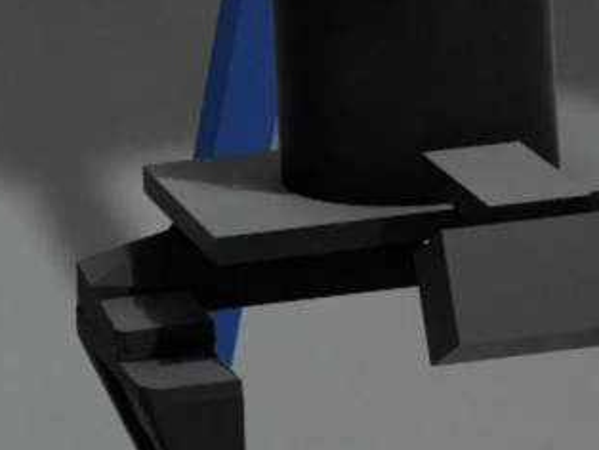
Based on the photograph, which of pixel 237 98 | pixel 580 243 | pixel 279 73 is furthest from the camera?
pixel 237 98

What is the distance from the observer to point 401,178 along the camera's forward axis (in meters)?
1.138

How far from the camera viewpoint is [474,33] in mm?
1133

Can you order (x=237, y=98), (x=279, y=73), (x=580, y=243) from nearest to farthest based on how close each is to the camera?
1. (x=580, y=243)
2. (x=279, y=73)
3. (x=237, y=98)

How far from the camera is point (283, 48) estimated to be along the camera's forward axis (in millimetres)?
1149

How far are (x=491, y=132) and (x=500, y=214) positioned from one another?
0.065 meters

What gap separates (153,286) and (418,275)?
9.8 cm

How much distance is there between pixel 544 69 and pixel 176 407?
10.2 centimetres

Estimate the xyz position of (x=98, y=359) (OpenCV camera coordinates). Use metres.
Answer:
(-0.041, 0.028, 1.175)

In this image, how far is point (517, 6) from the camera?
1138 millimetres

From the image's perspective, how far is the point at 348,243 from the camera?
113.2 centimetres

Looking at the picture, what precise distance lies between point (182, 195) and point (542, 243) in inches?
4.39

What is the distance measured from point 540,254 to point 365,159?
77 millimetres

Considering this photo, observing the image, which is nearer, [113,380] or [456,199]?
[456,199]

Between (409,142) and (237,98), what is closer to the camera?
(409,142)

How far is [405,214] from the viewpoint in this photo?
1.133 metres

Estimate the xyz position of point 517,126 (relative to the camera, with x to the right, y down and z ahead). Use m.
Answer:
(0.044, -0.020, 1.143)

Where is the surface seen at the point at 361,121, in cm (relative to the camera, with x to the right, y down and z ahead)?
(1.2, -2.1, 113.7)

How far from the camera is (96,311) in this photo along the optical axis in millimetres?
1165

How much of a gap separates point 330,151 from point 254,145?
51.23 inches

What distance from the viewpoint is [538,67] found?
1.147 meters

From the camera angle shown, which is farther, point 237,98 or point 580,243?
point 237,98

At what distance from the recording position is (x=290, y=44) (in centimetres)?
114.5
